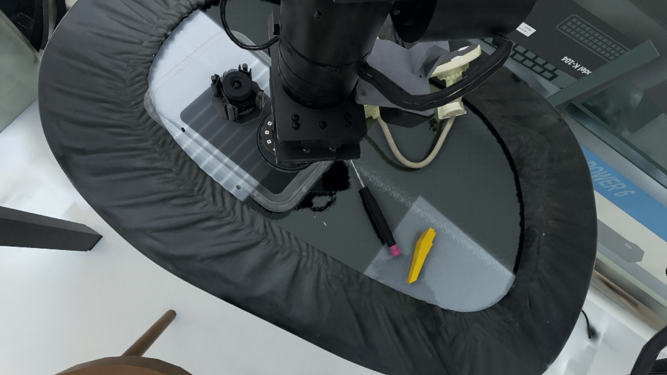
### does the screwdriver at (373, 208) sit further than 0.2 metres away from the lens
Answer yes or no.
yes

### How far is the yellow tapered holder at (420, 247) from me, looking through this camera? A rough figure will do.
Approximately 0.39 metres.

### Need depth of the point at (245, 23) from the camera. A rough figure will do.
The depth is 0.42 metres.

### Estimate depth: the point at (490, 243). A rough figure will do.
0.42 metres.

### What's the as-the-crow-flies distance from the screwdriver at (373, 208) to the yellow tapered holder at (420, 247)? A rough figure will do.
roughly 0.07 metres

